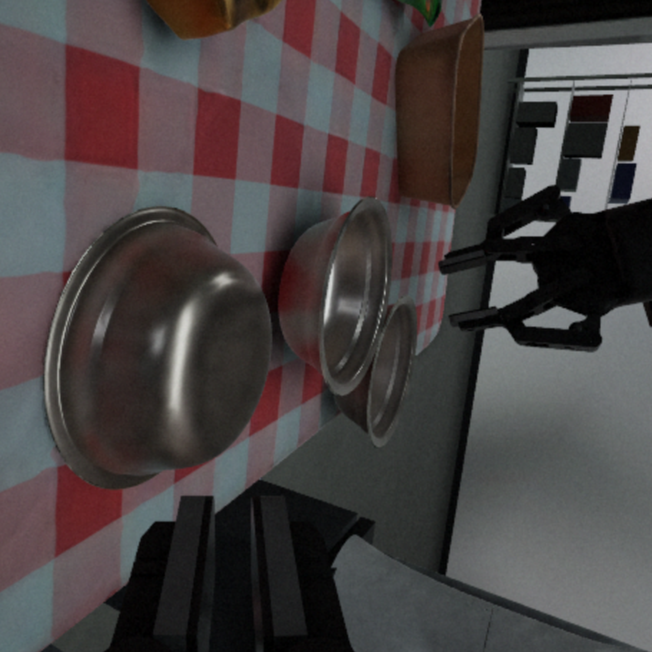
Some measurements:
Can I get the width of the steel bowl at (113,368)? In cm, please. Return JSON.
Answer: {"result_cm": 10.7}
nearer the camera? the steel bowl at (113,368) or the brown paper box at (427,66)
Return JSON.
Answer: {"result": "steel bowl"}
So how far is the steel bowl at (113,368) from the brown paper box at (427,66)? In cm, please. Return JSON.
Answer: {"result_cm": 41.3}
